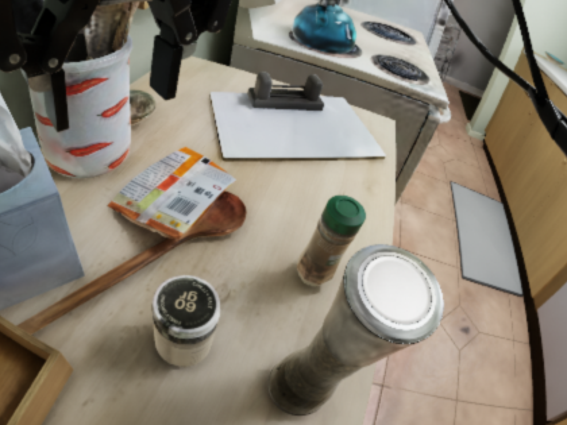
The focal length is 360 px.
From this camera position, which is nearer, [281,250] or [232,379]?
[232,379]

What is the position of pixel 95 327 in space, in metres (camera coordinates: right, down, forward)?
(-0.178, 0.122, 0.310)

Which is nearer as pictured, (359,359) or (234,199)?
(359,359)

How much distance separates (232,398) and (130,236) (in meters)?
0.218

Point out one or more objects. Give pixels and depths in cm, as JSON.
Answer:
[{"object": "brown wooden spoon", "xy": [215, 224], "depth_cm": 43.4}, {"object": "pepper grinder", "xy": [316, 378], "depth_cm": 25.6}, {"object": "spice bottle", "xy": [320, 270], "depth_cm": 38.2}, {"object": "blue tissue box", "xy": [33, 247], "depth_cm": 26.2}, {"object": "small jar", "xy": [195, 354], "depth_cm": 29.0}]

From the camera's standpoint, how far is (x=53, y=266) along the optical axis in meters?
0.296

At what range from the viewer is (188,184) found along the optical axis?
0.425m

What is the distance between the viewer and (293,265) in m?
0.429

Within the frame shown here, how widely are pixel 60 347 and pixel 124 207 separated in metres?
0.188

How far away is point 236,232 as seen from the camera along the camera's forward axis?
441 mm

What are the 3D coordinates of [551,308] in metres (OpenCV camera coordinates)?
(1.337, 0.533, 1.419)

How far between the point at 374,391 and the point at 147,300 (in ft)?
3.930

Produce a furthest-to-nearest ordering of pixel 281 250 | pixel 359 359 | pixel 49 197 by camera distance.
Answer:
pixel 281 250
pixel 49 197
pixel 359 359

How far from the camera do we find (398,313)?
0.184 m

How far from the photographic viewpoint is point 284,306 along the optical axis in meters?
0.387

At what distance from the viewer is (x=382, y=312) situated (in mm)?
182

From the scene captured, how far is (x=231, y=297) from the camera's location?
14.92 inches

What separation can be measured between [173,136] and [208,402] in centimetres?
39.8
